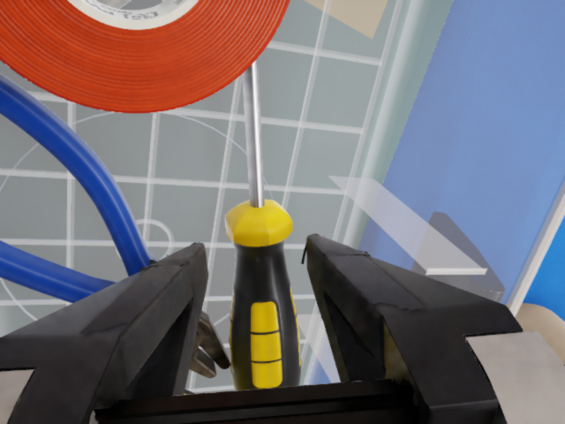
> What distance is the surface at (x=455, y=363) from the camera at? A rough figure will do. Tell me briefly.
Looking through the camera, the surface at (x=455, y=363) is about 8 cm away.
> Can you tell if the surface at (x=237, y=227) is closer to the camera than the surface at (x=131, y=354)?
no
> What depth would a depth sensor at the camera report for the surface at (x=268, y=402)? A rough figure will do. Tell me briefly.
The surface at (x=268, y=402) is at a depth of 9 cm.
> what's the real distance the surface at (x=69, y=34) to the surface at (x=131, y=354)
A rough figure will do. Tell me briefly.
The surface at (x=69, y=34) and the surface at (x=131, y=354) are 7 cm apart.
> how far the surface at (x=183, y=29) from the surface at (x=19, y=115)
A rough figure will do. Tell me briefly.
The surface at (x=19, y=115) lies at a distance from the surface at (x=183, y=29) of about 5 cm.
